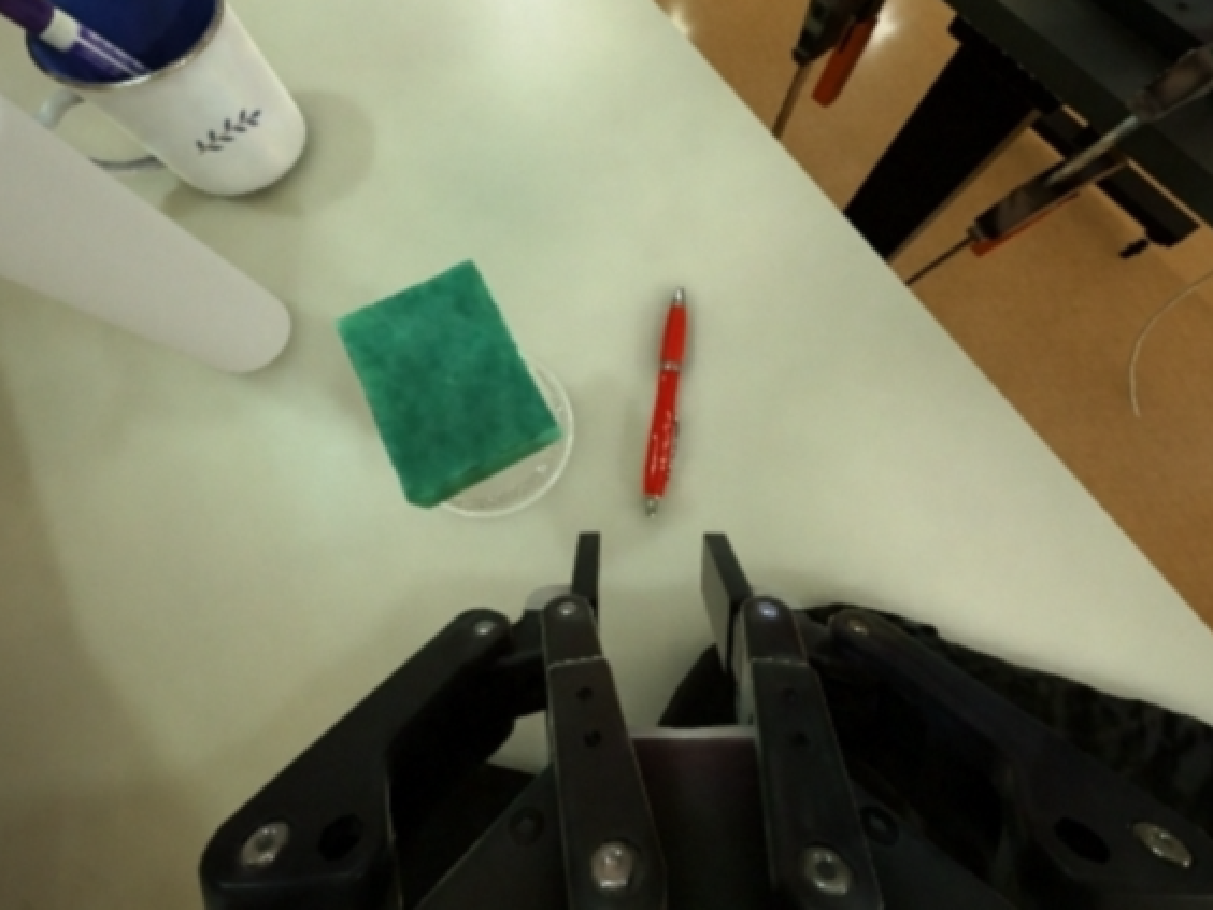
Depth to the purple marker at (102,63), please. I need it in centimeters. Roughly is fine.
=> 26 centimetres.
Compute the depth of the red pen in camera coordinates. I need it in centimeters. Roughly is fine.
=> 27 centimetres.
How wide should I open the fingers to get around the green sponge at (495,414)? I need it in centimeters. Roughly is fine.
=> 6 centimetres.
please estimate depth for the green sponge at (495,414)
I need it in centimeters. Roughly is fine.
=> 18 centimetres.
